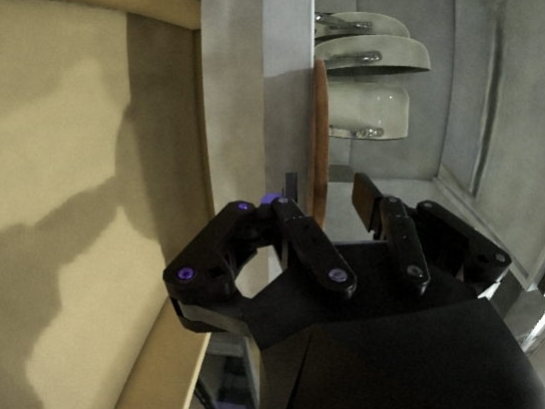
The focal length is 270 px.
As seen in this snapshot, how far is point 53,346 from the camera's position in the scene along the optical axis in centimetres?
13.5

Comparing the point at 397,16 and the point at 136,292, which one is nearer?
the point at 136,292

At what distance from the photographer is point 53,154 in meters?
0.15

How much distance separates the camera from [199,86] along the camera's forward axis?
15.65 inches

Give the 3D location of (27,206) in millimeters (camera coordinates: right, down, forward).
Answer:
(-163, 3, 126)

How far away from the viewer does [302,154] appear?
204 millimetres

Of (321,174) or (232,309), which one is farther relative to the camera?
(321,174)

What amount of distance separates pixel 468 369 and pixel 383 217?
8.9 centimetres

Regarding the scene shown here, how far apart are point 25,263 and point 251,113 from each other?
21.9cm

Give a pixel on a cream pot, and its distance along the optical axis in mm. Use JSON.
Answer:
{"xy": [352, 101], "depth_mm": 510}

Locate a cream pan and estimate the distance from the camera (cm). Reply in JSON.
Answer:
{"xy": [412, 53], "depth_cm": 42.3}

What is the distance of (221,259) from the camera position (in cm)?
9.0

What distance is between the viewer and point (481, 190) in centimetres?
58.5

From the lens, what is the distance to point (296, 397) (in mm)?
41

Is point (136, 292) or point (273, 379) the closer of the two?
point (273, 379)

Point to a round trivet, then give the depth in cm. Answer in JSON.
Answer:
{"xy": [322, 106], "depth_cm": 15.3}

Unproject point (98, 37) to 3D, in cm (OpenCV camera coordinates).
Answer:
(-15.4, -14.3, 16.7)

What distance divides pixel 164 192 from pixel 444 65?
2.952 feet

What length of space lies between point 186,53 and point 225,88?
0.20 m

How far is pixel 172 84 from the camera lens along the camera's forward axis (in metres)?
0.32
